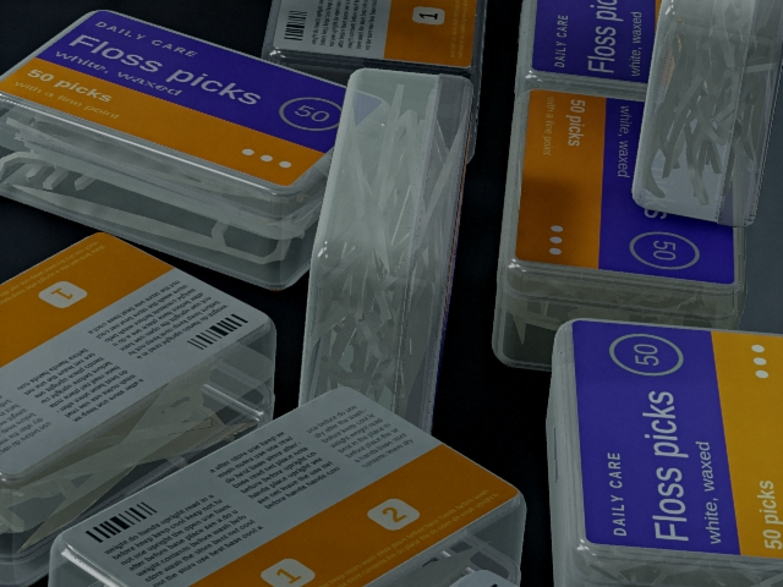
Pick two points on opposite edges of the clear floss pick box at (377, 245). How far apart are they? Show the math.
Actual size: about 3.1 cm
Edge pixels: (314, 237), (456, 256)
Size in the image = sqrt((456 - 314)^2 + (256 - 237)^2) = 143 px
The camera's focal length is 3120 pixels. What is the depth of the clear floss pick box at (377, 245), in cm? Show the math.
Distance = focal length * actual size / size in the image = 3120 * 3.1 / 143 = 67.6 cm
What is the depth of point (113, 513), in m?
0.62
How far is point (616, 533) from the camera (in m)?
0.62
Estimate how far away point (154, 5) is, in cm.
86.0
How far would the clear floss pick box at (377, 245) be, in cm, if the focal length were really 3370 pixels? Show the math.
Distance = focal length * actual size / size in the image = 3370 * 3.1 / 143 = 73.1 cm
